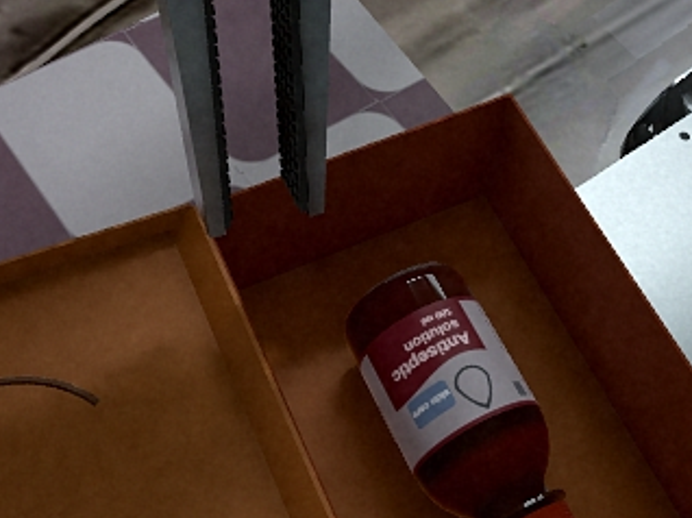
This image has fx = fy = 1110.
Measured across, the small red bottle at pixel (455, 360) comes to 4.6 cm.
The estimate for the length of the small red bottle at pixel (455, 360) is 8.5 cm.
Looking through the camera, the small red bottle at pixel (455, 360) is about 35.1 cm away.
